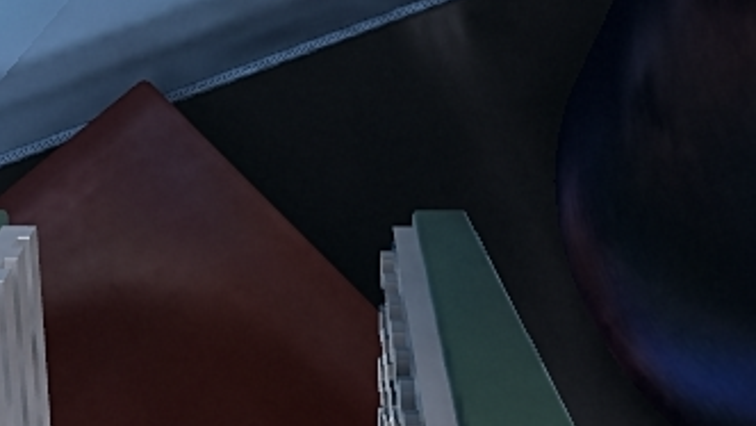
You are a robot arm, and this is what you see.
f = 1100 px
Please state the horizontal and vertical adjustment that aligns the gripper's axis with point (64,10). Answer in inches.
Move 0.8 inches to the left and 0.9 inches up.

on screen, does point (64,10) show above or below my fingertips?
In the photo, point (64,10) is above the fingertips.

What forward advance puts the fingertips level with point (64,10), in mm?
Looks like 34 millimetres.

